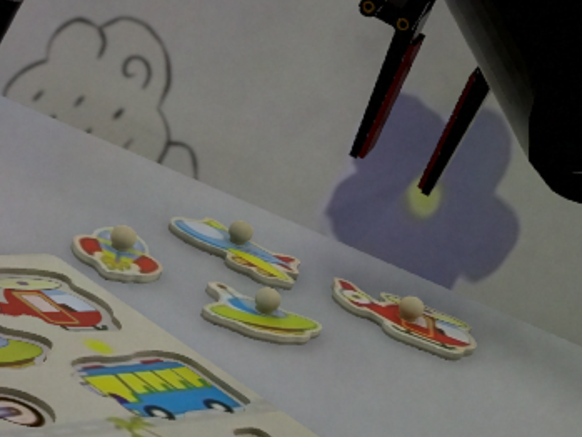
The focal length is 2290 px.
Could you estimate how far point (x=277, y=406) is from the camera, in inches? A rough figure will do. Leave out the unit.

41

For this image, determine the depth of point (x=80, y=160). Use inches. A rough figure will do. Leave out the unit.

50

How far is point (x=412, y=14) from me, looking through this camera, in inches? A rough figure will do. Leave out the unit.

45

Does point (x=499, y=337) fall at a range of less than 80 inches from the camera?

Yes

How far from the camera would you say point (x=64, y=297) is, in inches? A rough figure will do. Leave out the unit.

41

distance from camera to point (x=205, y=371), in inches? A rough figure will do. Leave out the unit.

40

